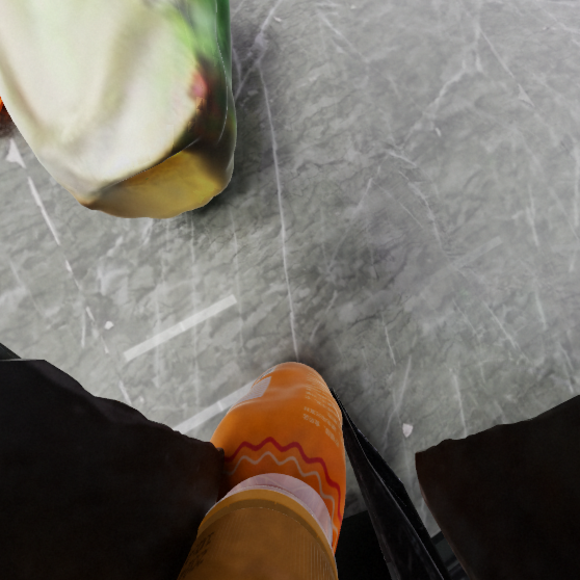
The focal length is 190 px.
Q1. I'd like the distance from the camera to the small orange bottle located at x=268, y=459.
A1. 6.9 centimeters

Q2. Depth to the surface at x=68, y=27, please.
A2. 6.4 centimeters

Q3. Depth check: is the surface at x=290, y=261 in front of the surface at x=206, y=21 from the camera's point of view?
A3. no

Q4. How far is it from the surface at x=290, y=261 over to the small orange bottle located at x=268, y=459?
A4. 12.3 centimeters

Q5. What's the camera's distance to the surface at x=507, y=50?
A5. 17.2 centimeters

